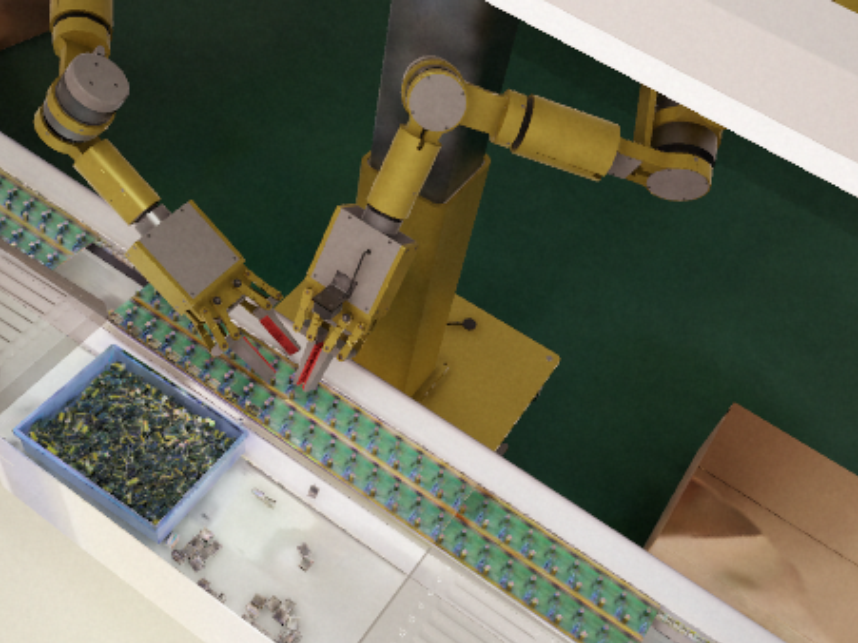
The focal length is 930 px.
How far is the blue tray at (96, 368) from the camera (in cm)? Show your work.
Real size ≈ 19.9 cm
Edge pixels: (60, 387), (207, 490)
Apparent size = √((207 - 60)² + (490 - 387)²) = 179 px
Distance = focal length × real size / apparent size = 930 × 19.9 / 179 = 103.4 cm
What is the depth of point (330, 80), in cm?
264.5
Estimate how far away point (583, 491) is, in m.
1.975
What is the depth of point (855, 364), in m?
2.332
